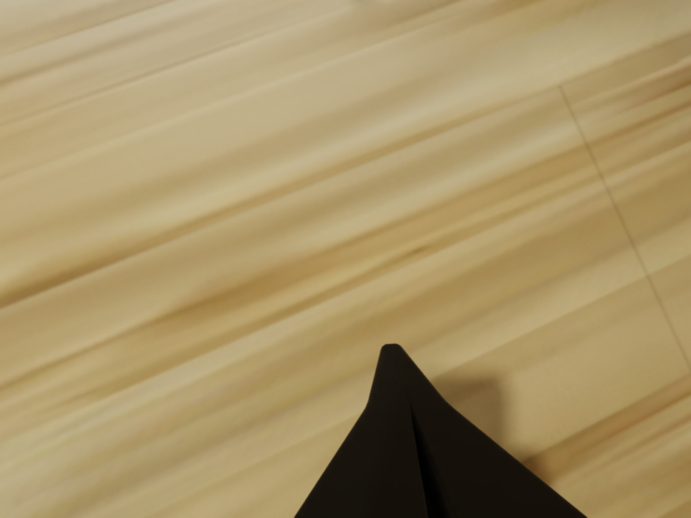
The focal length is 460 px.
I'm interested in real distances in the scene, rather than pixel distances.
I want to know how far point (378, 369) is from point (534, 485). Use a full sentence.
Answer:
The estimated distance from point (534, 485) to point (378, 369) is 4.5 centimetres.
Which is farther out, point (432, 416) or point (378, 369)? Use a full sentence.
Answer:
Comparing point (432, 416) with point (378, 369), the object at greater depth is point (378, 369).
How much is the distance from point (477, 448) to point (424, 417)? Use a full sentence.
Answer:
Measured point to point, point (477, 448) and point (424, 417) are 1.2 centimetres apart.
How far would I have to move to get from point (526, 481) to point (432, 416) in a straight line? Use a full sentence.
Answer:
Point (432, 416) lies at a distance from point (526, 481) of about 2.0 centimetres.
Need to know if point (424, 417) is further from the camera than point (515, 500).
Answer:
Yes.
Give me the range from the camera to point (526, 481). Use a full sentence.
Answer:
By my estimate, point (526, 481) is 6.4 centimetres from the camera.
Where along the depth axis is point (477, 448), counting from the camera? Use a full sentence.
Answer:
The distance from the camera to point (477, 448) is 7.2 centimetres.
